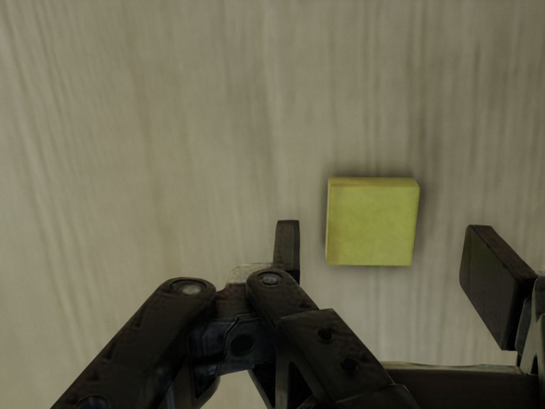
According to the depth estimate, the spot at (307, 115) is 17.9 cm from the camera.
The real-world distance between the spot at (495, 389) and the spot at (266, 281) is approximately 5.2 cm.
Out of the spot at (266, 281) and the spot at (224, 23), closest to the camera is the spot at (266, 281).
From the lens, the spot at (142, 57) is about 17.4 cm away.
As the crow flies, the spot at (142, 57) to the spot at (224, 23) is 3.1 cm.
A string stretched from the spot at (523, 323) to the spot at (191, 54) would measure 12.9 cm.
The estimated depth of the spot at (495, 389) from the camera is 8.9 cm.
